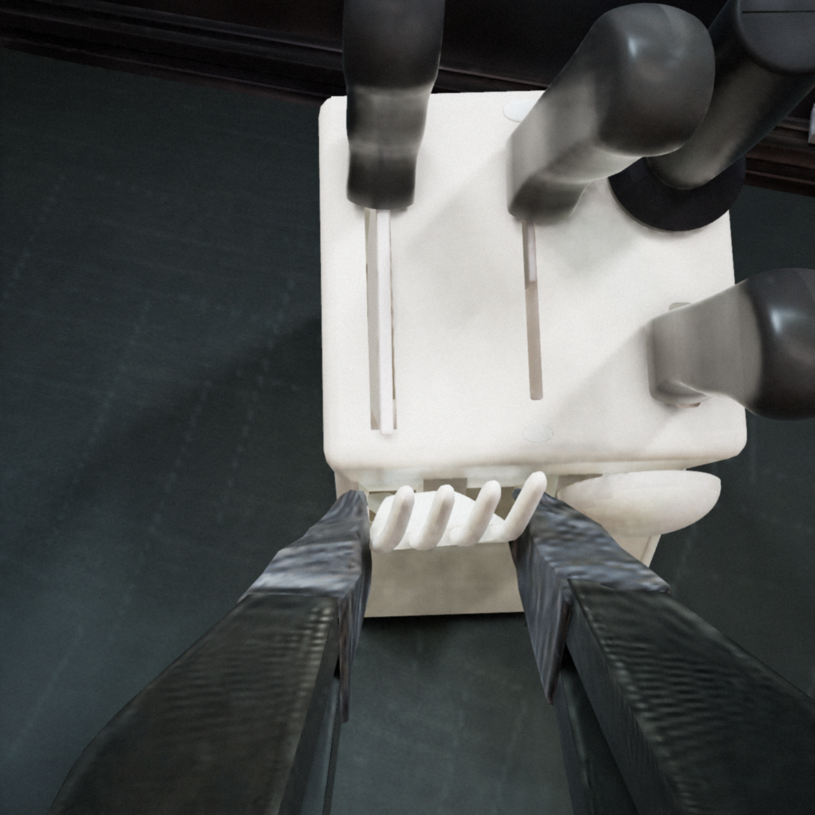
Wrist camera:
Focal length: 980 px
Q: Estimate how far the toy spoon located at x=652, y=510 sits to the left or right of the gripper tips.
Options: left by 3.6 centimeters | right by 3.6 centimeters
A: right by 3.6 centimeters
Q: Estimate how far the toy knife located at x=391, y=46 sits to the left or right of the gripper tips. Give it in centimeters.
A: left by 0.7 centimeters
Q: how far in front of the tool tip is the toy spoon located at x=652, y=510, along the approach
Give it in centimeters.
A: 0.6 centimeters
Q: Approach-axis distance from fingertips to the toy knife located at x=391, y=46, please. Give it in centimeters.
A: 0.5 centimeters
